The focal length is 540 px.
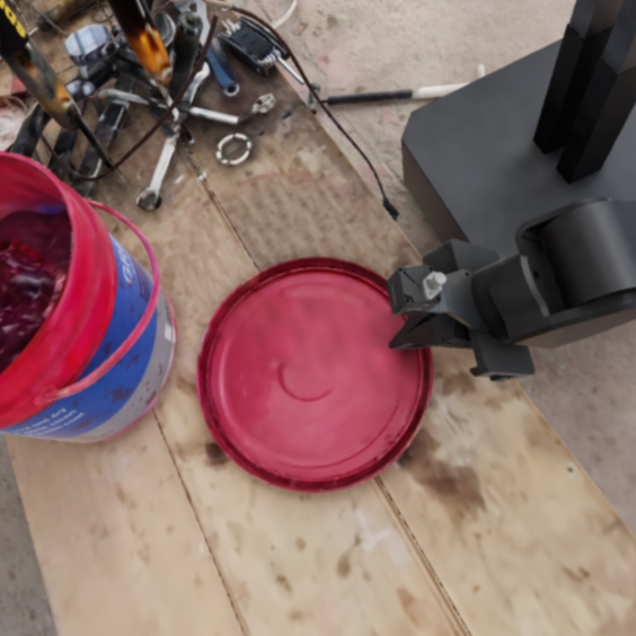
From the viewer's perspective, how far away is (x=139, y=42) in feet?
1.612

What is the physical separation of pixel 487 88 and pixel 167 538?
4.264 feet

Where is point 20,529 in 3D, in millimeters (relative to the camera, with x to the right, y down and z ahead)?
(-347, 245, 646)

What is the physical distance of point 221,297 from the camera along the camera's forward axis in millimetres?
539

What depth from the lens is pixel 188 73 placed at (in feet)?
1.857

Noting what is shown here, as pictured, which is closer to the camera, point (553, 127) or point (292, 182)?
point (292, 182)

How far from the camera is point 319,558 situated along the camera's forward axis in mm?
451

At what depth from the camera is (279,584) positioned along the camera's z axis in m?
0.451

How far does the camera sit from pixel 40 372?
1.159ft

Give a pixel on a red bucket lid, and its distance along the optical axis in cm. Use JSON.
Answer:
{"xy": [290, 397], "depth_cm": 49.1}

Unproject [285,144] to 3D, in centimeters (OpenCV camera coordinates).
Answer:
(-3.5, -19.1, 58.3)

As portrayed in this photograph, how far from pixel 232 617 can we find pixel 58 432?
0.202 m

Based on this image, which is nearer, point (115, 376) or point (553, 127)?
point (115, 376)

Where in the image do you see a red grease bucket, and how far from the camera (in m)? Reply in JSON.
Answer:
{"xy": [25, 307], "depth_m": 0.440}

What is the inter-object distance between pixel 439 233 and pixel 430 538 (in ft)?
3.651

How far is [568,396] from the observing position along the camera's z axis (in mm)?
1346

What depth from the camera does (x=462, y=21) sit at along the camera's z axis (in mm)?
1752

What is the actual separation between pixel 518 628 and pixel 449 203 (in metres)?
1.008

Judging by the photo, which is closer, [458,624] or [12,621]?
[458,624]
